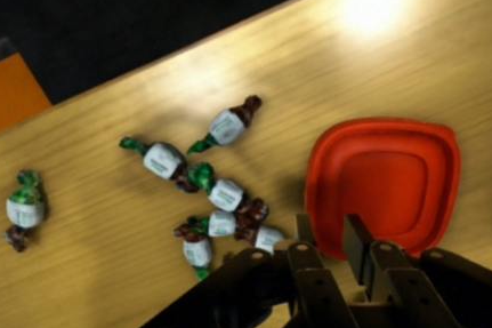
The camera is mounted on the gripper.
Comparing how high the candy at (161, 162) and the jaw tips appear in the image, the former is higher.
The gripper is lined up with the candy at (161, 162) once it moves 10.6 centimeters left and 2.5 centimeters up.
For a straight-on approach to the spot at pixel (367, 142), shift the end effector 3.8 centimeters right and 3.8 centimeters up.
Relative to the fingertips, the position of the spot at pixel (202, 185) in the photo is higher.
